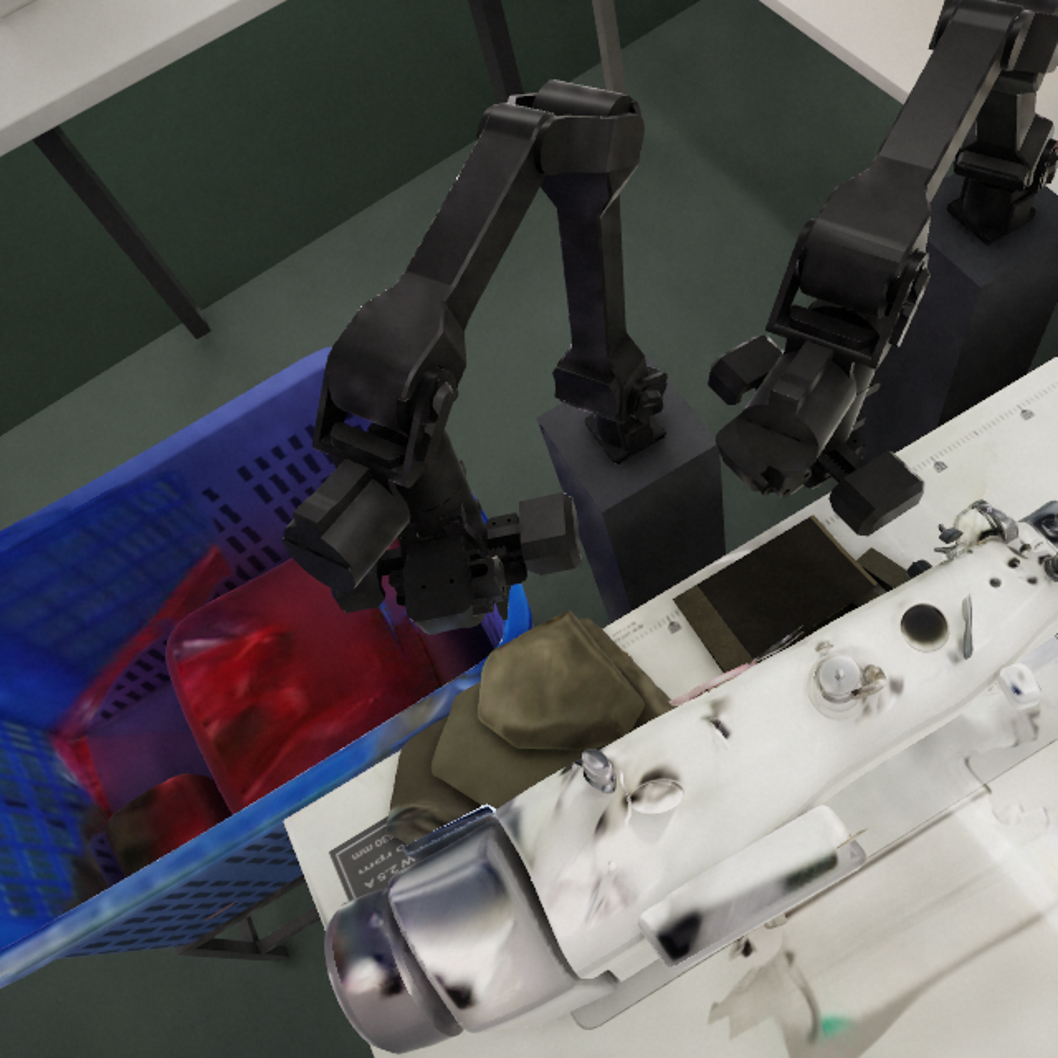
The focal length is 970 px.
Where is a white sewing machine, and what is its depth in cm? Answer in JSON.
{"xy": [607, 926], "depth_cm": 60.2}
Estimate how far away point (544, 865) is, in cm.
62.7
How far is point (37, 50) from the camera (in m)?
1.500
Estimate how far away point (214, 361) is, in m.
2.129
